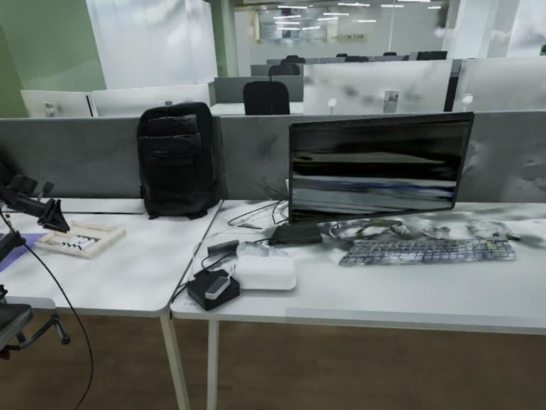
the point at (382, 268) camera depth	108.7cm.
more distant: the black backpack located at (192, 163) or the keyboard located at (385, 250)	The black backpack.
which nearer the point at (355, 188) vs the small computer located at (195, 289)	The small computer located at (195, 289).
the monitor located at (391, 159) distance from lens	111.3cm.
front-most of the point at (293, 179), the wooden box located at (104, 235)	The point at (293, 179).
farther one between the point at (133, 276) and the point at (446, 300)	The point at (133, 276).
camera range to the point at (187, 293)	100.5cm.
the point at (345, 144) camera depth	107.9cm.
